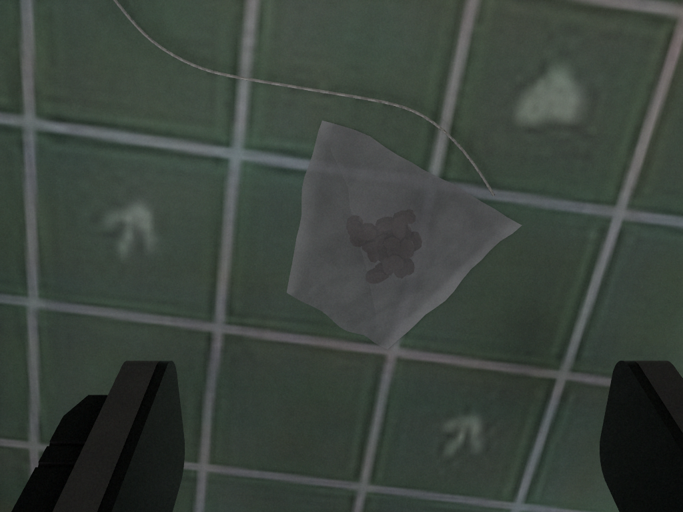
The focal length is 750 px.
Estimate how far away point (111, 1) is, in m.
0.169
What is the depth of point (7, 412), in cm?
21.9
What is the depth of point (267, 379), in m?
0.214
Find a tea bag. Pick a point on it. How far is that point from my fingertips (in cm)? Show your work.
Where the fingertips would meet: at (394, 408), depth ~ 11.9 cm
Tea bag: at (362, 249), depth ~ 17.7 cm
Ahead = object depth - fingertip depth = 17.7 - 11.9 = 5.8 cm
Right of the fingertips ~ -0.3 cm
Down from the fingertips ~ -2.6 cm
Distance = sqrt(ahead**2 + right**2 + down**2) = sqrt(5.8**2 + (-0.3)**2 + (-2.6)**2) = 6.4 cm
